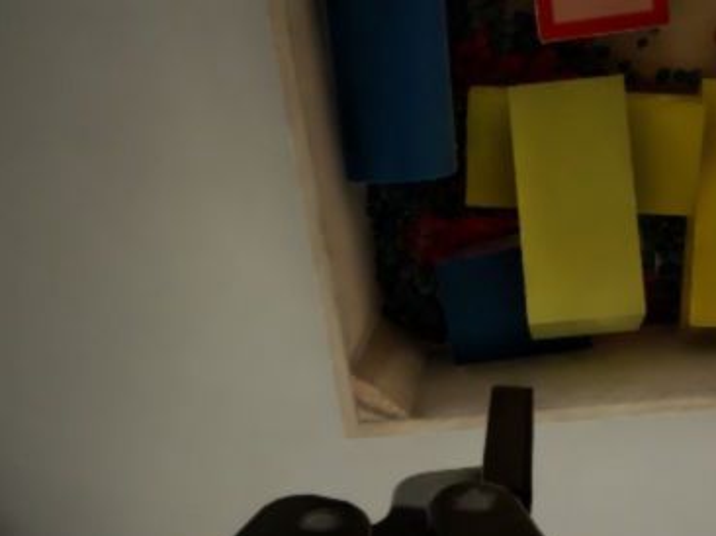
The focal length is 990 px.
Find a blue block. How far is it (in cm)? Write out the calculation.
Position in the image: (368, 55)
Opposite edges: (334, 93), (449, 84)
Span in the image = √((449 - 334)² + (93 - 84)²) = 115 px
True span ≈ 2.8 cm
Distance = focal length × true span / span in the image = 990 × 2.8 / 115 = 24.1 cm
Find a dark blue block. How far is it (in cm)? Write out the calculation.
Position in the image: (484, 298)
Opposite edges: (498, 239), (524, 357)
Span in the image = √((524 - 498)² + (357 - 239)²) = 121 px
True span ≈ 3.3 cm
Distance = focal length × true span / span in the image = 990 × 3.3 / 121 = 27.0 cm
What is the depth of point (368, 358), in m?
0.25
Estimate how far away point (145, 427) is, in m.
0.31
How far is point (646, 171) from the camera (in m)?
0.25
